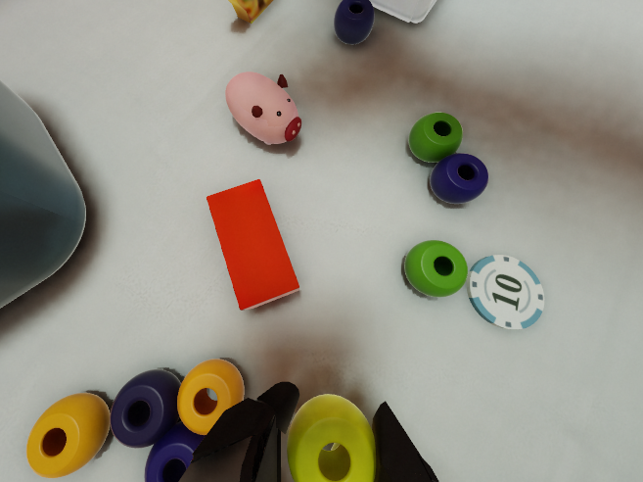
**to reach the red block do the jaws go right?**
No

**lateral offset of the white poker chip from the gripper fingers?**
Estimate: 10.6 centimeters to the right.

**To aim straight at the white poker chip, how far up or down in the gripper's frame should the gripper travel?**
Roughly 1.8 centimeters up.

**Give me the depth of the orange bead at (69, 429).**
Roughly 11.5 centimeters.

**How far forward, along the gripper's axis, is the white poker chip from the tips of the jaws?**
Around 5.2 centimeters to go.

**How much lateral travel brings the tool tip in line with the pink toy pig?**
3.8 centimeters to the left, approximately.

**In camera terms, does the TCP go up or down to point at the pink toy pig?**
The gripper should go up.

